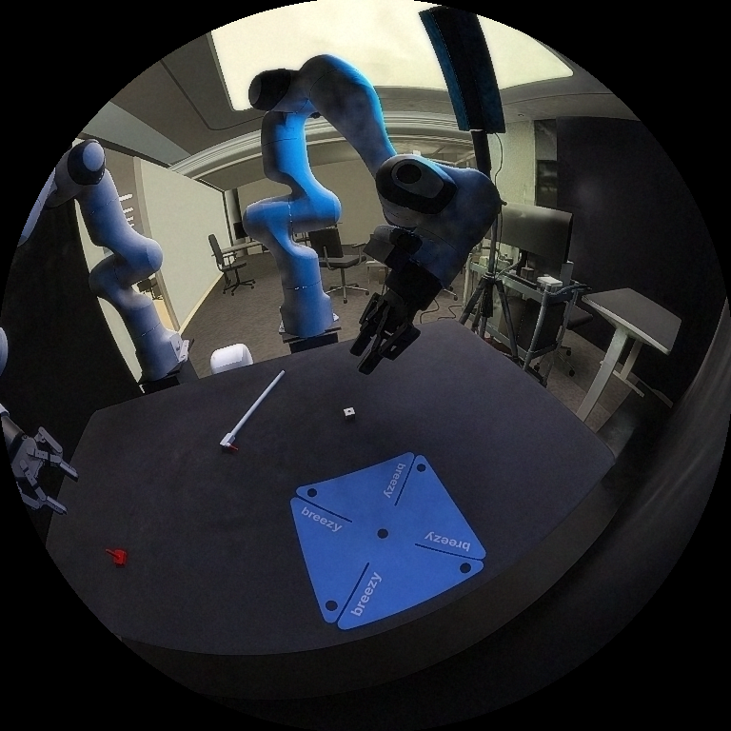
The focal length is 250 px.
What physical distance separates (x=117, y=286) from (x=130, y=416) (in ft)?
1.126

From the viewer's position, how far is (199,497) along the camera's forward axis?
0.307 m

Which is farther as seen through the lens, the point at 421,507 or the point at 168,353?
the point at 168,353

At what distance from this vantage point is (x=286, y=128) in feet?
1.216

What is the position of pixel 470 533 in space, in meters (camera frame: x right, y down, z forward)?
(0.135, 0.215, 0.256)

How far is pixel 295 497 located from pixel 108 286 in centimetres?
69.9

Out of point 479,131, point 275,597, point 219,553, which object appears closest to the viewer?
point 275,597

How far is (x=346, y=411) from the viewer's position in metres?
0.441

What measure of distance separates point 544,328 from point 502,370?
0.932 metres

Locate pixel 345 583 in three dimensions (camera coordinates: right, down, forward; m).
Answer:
(-0.024, 0.255, 0.219)

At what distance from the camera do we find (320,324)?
2.272 ft

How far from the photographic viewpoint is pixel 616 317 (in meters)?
0.814

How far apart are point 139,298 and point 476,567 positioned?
0.905 meters

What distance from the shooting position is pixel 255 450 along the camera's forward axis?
389 millimetres

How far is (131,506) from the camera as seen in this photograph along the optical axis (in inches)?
10.41

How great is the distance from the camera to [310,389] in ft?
1.682

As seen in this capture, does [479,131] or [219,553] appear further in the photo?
[479,131]
